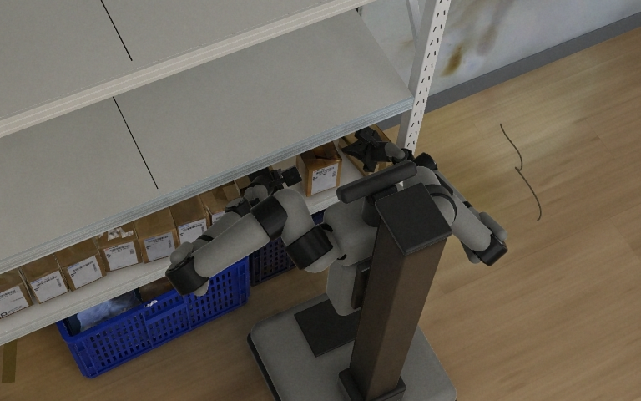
the blue plastic crate seen at column 237, row 286 distance from lens (m):
2.99
pixel column 253, row 249 range from camera (m):
2.11
measured depth of pixel column 420, row 111 (m):
2.58
camera-to-pixel column 133, row 185 distance (m):
2.34
camera range to pixel column 390, row 176 (m):
2.02
depth at pixel column 336, row 118 (m):
2.46
distance from camera to pixel column 375, row 307 (m):
2.22
